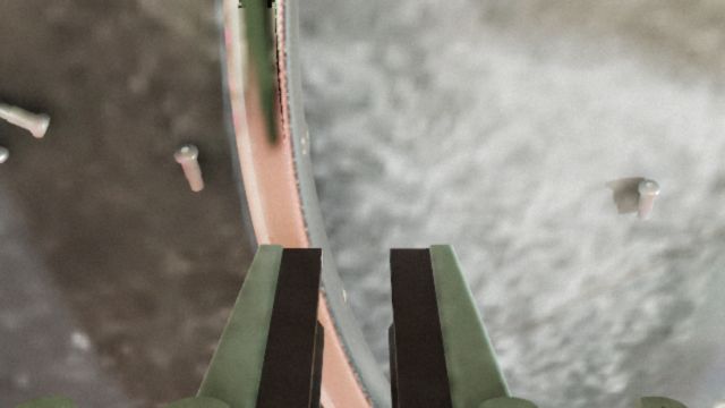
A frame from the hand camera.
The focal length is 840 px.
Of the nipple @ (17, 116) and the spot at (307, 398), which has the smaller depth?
The closer one is the spot at (307, 398).
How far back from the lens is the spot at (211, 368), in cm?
Roughly 12.5 centimetres.
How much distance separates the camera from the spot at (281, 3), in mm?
166 millimetres from the camera.
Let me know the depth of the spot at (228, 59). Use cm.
I'd say 17.1 centimetres.
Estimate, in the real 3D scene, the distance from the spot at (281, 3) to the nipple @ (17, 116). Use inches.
~3.2 inches
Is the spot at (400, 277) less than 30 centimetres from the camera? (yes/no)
Yes
